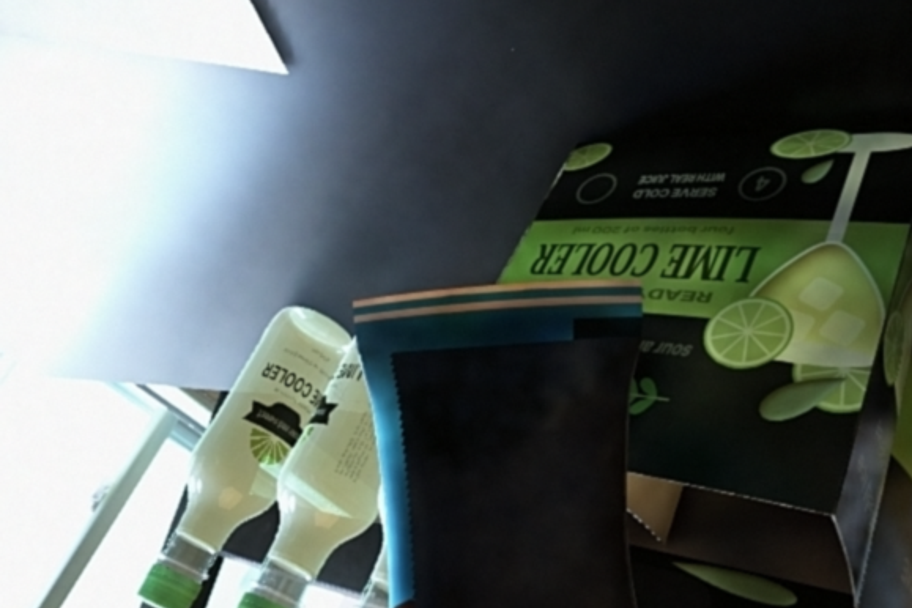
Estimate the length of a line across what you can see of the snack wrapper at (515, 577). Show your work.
Actual span ≈ 3.9 cm
Opposite edges: (389, 584), (631, 571)
Span in the image = √((631 − 389)² + (584 − 571)²) = 242 px
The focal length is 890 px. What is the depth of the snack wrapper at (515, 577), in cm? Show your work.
Distance from the camera = focal length × actual span / span in the image = 890 × 3.9 / 242 = 14.3 cm
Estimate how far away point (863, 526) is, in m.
0.20
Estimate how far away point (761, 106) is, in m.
0.25
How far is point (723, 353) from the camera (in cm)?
21.1
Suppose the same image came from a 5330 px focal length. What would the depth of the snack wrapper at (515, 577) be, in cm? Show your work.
Distance from the camera = focal length × actual span / span in the image = 5330 × 3.9 / 242 = 85.9 cm
